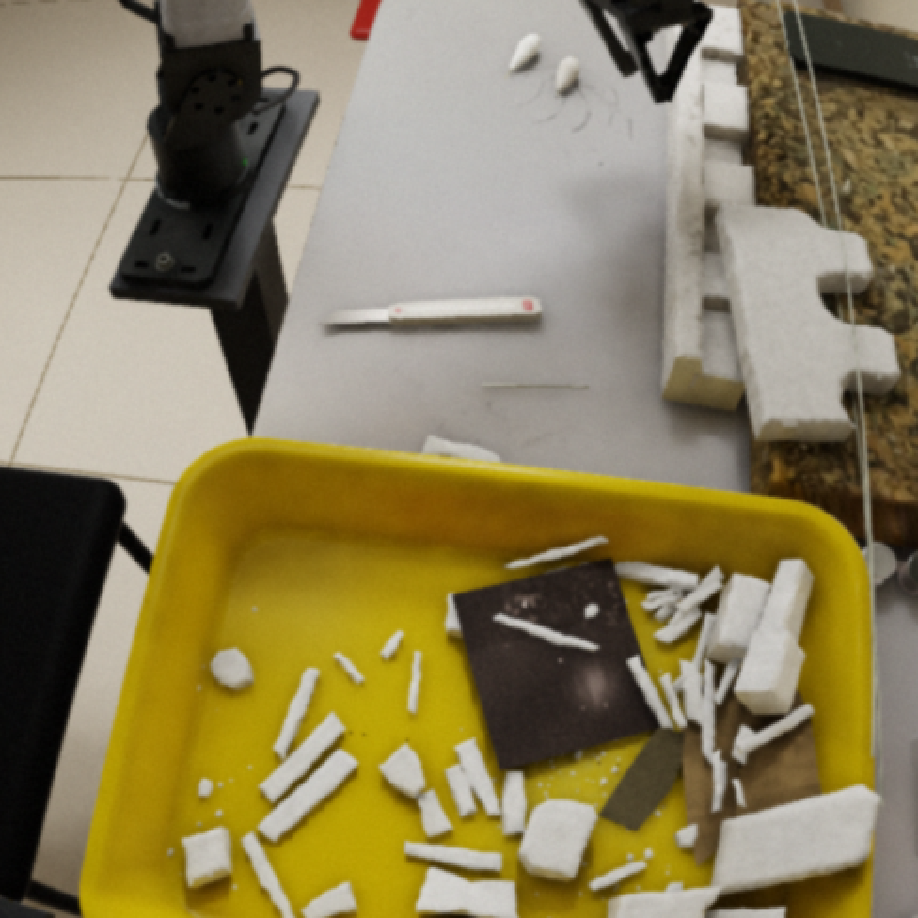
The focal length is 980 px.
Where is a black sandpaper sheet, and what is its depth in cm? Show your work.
Position in the image: (542, 708)
Edge pixels: (534, 575), (580, 748)
Span in pixels = √((580 - 534)² + (748 - 575)²) = 179 px
True span ≈ 10.1 cm
Depth = focal length · true span / span in pixels = 980 · 10.1 / 179 = 55.3 cm
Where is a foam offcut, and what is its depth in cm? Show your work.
Position in the image: (471, 900)
Edge pixels: (421, 890), (514, 899)
Span in pixels = √((514 - 421)² + (899 - 890)²) = 93 px
True span ≈ 4.8 cm
Depth = focal length · true span / span in pixels = 980 · 4.8 / 93 = 50.6 cm
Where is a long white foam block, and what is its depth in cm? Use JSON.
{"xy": [824, 843], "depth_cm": 44.4}
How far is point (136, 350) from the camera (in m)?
1.617
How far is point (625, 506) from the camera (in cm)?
53.7
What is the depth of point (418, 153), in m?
0.713
